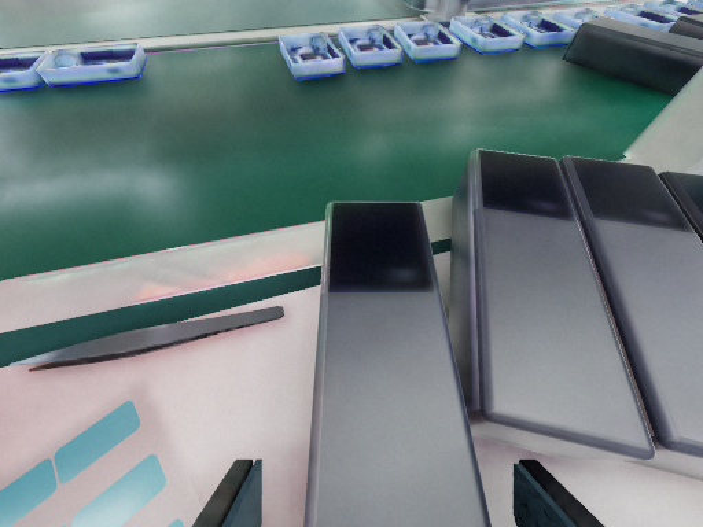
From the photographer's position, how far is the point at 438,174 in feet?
0.827

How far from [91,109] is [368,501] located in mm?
468

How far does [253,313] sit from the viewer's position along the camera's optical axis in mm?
153

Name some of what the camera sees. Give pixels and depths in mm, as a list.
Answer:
- black tweezers (73, 354): 132 mm
- white rail (39, 290): 168 mm
- blue-white tray (305, 56): 401 mm

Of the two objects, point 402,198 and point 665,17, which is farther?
point 665,17

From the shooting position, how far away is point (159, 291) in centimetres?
16.8

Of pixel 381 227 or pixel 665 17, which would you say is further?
pixel 665 17

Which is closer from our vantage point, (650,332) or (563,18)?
(650,332)

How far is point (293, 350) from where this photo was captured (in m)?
0.146

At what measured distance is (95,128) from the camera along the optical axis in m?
0.296

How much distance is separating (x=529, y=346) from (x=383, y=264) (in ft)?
0.215

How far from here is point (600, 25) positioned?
364mm

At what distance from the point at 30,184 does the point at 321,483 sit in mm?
350

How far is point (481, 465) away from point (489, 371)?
5.3 centimetres

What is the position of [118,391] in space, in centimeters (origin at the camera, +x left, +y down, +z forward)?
(11.5, 6.4, 13.4)

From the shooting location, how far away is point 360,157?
0.267 meters

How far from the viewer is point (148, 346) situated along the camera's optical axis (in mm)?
138

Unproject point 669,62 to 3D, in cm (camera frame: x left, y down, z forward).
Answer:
(-38.7, -24.5, 33.0)
